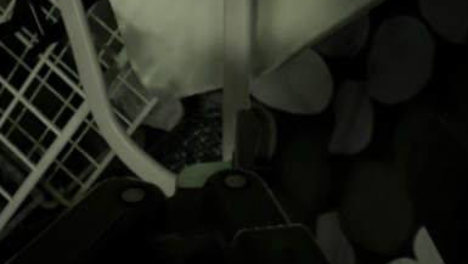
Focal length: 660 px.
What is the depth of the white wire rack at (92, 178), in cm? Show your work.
Physical span ≈ 3.4 cm
Opposite edges: (62, 158), (93, 181)
Span in the image = sqrt((93 - 62)^2 + (181 - 158)^2) = 39 px
Depth = focal length * physical span / span in the image = 660 * 3.4 / 39 = 57.5 cm
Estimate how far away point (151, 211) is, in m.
0.11
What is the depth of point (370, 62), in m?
0.61
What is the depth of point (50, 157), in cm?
32.7
